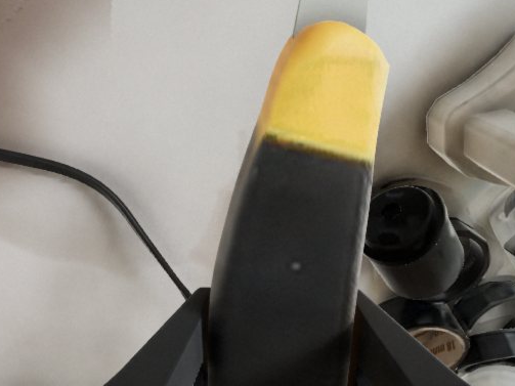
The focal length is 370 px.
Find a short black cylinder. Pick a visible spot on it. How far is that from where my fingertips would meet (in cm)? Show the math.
Where the fingertips would meet: at (277, 308), depth ≈ 8.3 cm
Short black cylinder: at (401, 247), depth ≈ 12.3 cm
Forward = object depth − fingertip depth = 12.3 − 8.3 = 4.0 cm
Right of the fingertips ≈ 4.3 cm
Down from the fingertips ≈ -0.7 cm
Total distance = √(forward² + right² + down²) = √(4.0² + 4.3² + (-0.7)²) = 5.9 cm
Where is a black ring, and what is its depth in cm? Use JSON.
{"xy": [514, 351], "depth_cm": 15.7}
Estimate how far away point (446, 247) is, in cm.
12.5
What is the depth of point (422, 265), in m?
0.124
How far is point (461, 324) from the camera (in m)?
0.175
